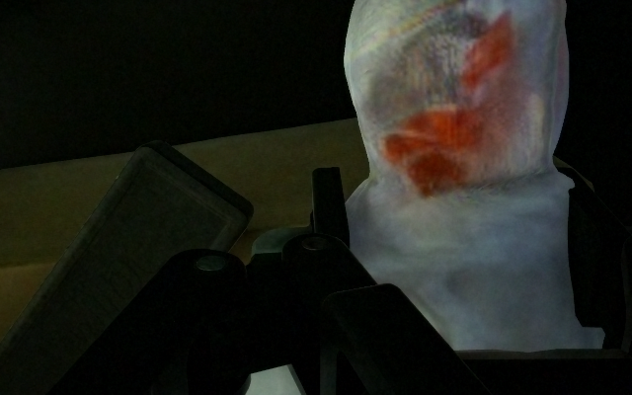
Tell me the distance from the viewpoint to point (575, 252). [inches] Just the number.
5.8

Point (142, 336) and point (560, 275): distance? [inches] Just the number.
3.6

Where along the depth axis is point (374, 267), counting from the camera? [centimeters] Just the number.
14.8

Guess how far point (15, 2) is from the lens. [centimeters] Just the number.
52.2

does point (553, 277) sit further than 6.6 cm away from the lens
yes

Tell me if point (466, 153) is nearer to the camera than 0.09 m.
no

